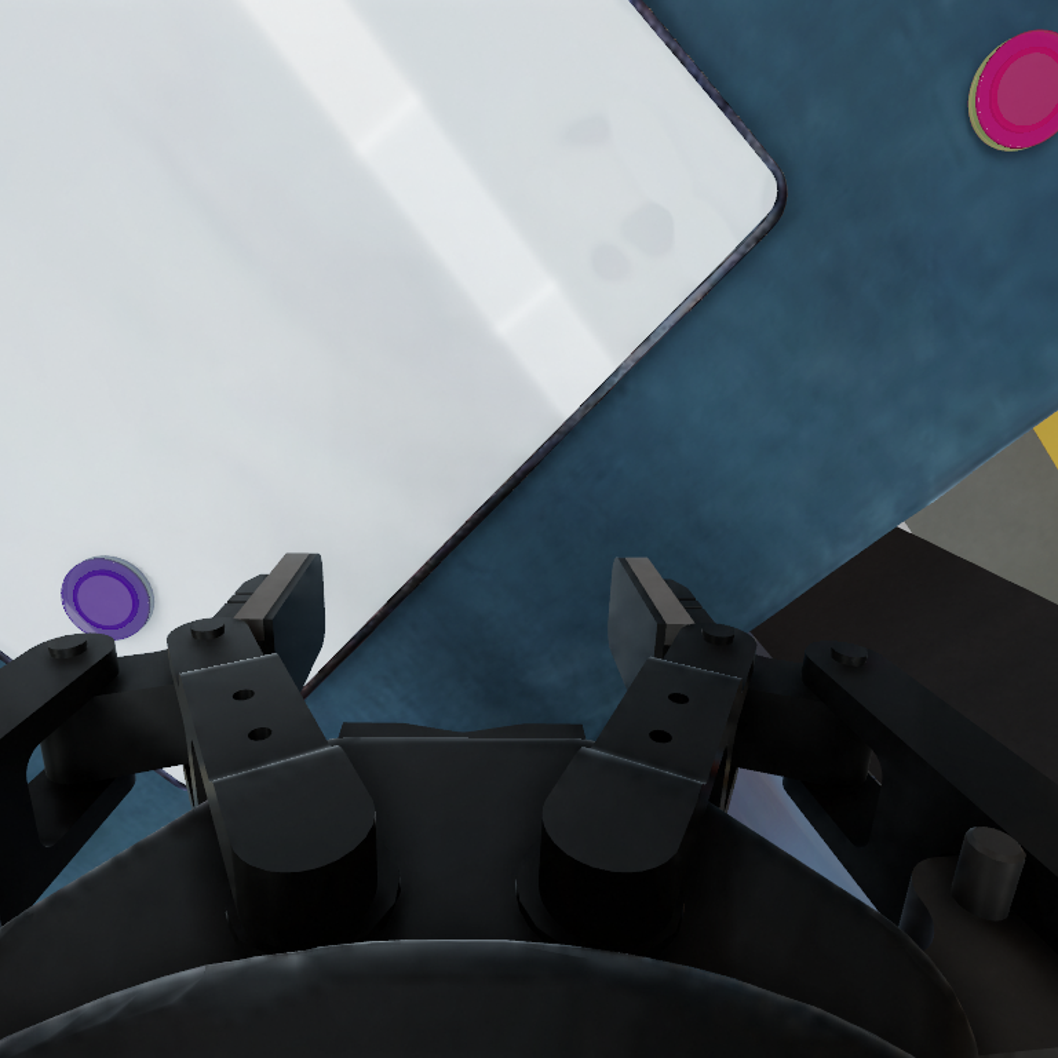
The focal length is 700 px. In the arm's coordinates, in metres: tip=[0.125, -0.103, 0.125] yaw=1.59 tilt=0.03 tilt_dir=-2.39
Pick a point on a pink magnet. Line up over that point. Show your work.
Pink magnet: pixel (1032, 104)
Spot straight below the gripper: (475, 503)
Error right in the image ≈ 0.160 m
Error up in the image ≈ 0.125 m
Image right, in the arm's axes = (cos(yaw), sin(yaw)) = (cos(1.59), sin(1.59)) = (-0.019, 1.000)
Image up, in the arm's axes = (-sin(yaw), cos(yaw)) = (-1.000, -0.019)
Move = error right × image right + error up × image up = 0.160 × (-0.019, 1.000) + 0.125 × (-1.000, -0.019) = (-0.128, 0.158) m
New position = tip + move = (0.125, -0.103) + (-0.128, 0.158) = (-0.003, 0.055) m
Length of the move = √((-0.128)² + 0.158²) = 0.203 m
Lined up to begin with (within 0.02 m)? 0.203 ≥ 0.02, so no
